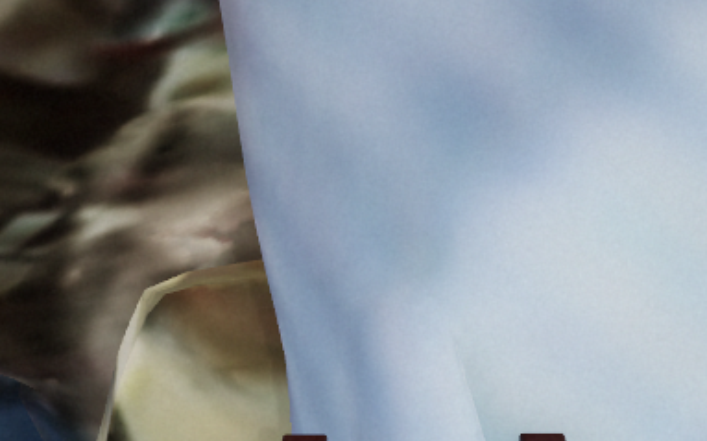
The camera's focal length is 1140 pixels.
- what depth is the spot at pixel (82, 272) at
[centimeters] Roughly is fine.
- roughly 17 centimeters
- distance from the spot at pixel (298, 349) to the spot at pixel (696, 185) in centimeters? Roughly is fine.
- roughly 4 centimeters
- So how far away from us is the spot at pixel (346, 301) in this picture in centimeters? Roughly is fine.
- roughly 10 centimeters
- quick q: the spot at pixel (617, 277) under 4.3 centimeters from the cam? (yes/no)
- no
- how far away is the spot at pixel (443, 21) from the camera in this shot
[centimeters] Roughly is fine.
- roughly 9 centimeters
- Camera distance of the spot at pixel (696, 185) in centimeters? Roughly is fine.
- roughly 9 centimeters
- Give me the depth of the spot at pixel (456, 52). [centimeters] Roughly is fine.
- roughly 9 centimeters
